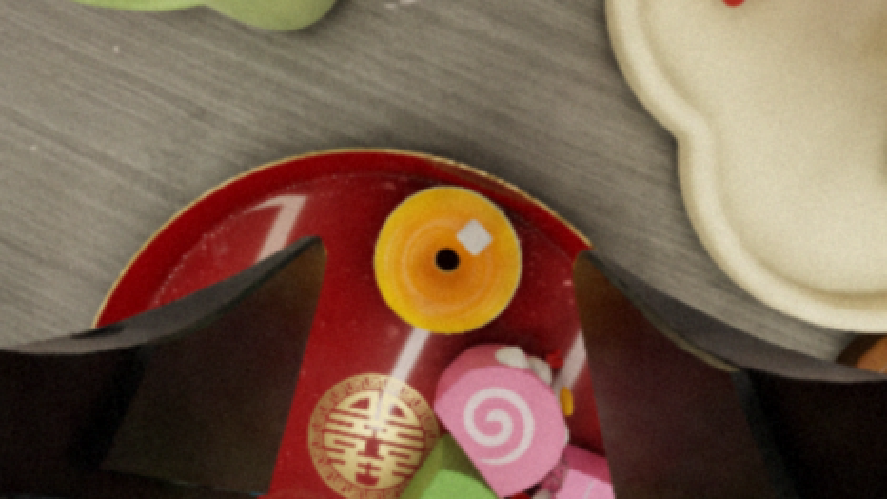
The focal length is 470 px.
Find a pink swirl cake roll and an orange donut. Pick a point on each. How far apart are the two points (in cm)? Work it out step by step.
Pink swirl cake roll: at (503, 406), depth: about 20.8 cm
Orange donut: at (436, 307), depth: about 20.8 cm
Gap across the image: about 5.3 cm
Depth gap = 20.8 - 20.8 = 0.0 cm
Total distance = sqrt(gap across the image^2 + depth gap^2) = sqrt(5.3^2 + 0.0^2) = 5.3 cm
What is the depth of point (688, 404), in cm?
7.8
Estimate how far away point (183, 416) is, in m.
0.08
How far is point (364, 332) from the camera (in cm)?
24.7
